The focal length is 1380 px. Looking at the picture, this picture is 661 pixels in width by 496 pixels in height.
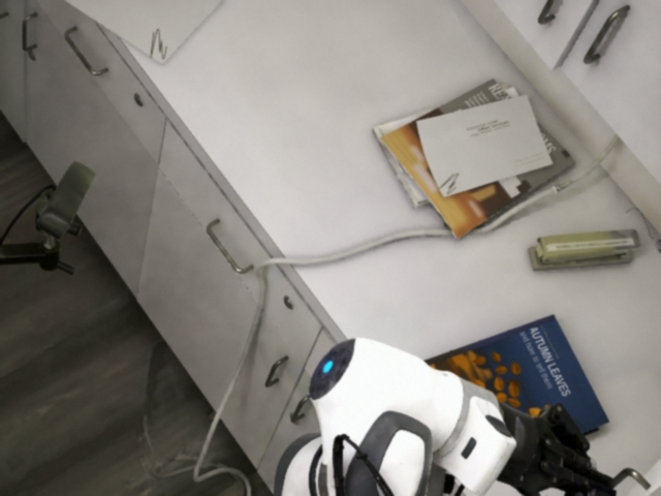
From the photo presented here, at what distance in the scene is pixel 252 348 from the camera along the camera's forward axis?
8.216 feet

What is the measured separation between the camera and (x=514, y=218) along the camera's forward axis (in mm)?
2306

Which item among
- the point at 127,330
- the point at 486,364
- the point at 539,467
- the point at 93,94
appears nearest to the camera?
the point at 539,467

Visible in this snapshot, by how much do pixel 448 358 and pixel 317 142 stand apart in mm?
440

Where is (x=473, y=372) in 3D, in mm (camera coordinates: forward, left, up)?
(2111, -218, -190)

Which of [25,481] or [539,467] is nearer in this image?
[539,467]

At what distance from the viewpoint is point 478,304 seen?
2.217 meters

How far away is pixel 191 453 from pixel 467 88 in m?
1.023

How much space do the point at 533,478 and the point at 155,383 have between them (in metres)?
1.682

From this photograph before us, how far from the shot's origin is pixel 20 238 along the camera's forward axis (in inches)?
121.02

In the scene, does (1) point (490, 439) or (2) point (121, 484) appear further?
(2) point (121, 484)

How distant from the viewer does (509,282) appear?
224.7 centimetres

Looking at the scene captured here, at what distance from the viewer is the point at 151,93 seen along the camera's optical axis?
2.321 metres

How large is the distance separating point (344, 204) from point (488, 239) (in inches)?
9.62

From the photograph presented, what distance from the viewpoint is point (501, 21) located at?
2.430m

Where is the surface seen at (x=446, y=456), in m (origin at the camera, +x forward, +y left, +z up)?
(1.349, -0.113, -0.203)

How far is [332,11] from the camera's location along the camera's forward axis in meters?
2.433
